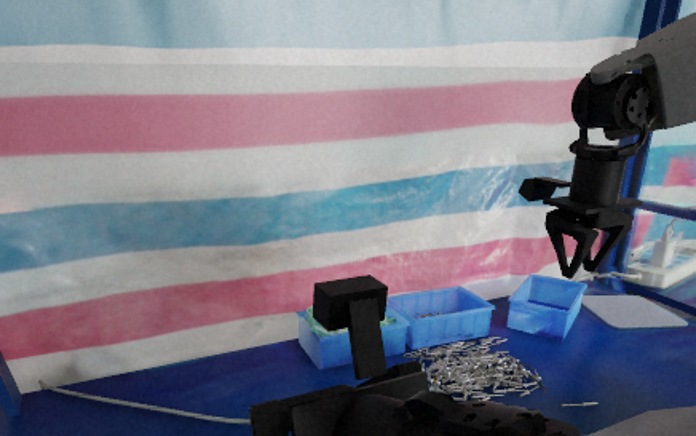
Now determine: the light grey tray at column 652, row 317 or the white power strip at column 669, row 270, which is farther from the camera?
The white power strip sits farther back.
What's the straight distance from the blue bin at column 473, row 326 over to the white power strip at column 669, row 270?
Straight line: 50.8cm.
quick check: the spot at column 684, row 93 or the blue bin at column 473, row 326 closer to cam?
The spot at column 684, row 93 is closer.
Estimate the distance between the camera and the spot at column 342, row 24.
78.9cm, roughly.
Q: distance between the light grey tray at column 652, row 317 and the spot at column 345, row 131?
roughly 61.1cm
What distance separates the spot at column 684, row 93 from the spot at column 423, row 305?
Just about 45.5cm.
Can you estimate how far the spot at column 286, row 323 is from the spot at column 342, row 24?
I get 46.1cm.
